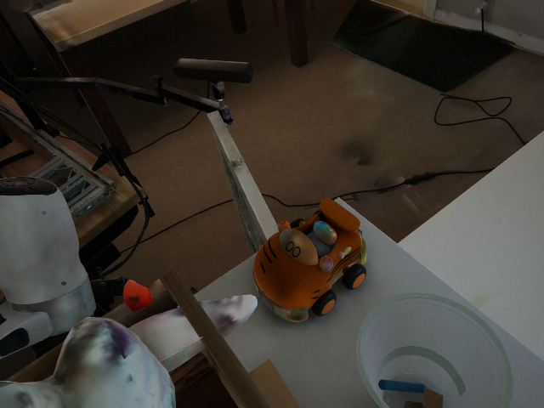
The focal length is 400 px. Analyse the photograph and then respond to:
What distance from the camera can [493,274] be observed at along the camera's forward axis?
0.63 m

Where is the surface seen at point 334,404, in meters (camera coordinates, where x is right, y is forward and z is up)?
(0.054, 0.346, -0.173)

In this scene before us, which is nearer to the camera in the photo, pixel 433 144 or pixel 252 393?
pixel 252 393

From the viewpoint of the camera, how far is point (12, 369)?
5.142ft

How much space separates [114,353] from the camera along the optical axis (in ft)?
0.52

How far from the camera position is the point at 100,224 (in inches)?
40.31

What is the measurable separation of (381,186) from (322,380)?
65.99 inches

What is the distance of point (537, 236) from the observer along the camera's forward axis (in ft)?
2.19

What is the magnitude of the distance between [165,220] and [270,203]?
539 mm

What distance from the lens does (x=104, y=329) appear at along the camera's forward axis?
169mm

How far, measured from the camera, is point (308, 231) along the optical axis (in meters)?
0.42

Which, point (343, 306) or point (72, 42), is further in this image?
point (72, 42)

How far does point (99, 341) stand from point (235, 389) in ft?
0.21

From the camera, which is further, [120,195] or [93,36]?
[93,36]

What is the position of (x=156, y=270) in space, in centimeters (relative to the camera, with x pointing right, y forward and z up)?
(-51.7, 179.5, -30.0)

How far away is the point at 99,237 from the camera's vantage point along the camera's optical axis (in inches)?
40.93

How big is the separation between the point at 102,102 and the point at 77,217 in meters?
1.33

